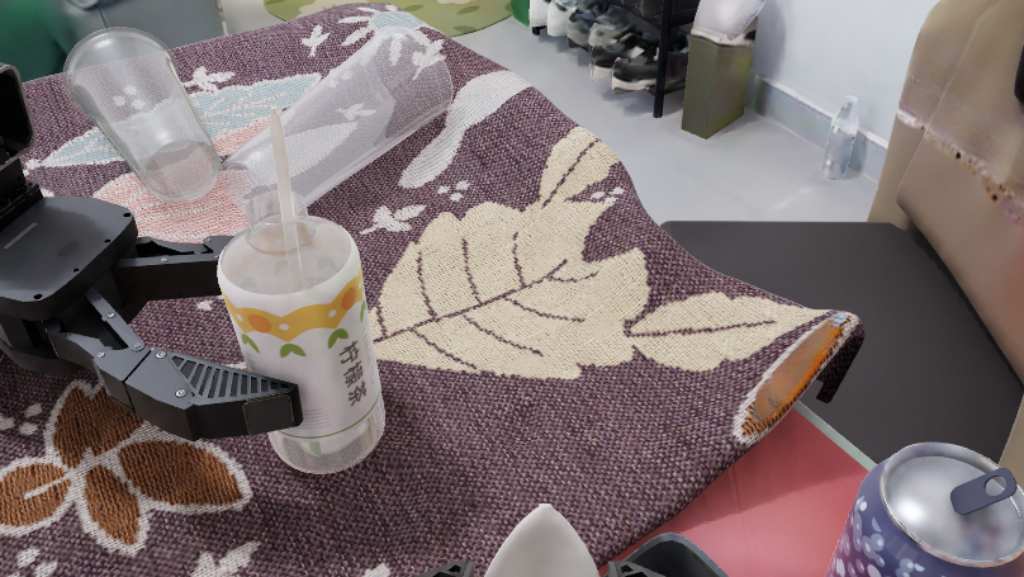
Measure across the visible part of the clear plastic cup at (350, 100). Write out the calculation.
Real size ≈ 7.2 cm
Endpoints: (331, 72), (386, 152)
Size in pixels = √((386 - 331)² + (152 - 72)²) = 97 px
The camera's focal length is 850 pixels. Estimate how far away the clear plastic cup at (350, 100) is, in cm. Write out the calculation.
Distance from the camera = focal length · real size / size in pixels = 850 · 7.2 / 97 = 63.1 cm
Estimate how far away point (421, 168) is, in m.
0.688
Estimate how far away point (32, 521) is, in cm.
43.5
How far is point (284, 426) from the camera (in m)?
0.412
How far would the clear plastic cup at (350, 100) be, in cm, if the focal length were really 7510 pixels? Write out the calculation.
Distance from the camera = focal length · real size / size in pixels = 7510 · 7.2 / 97 = 557.4 cm
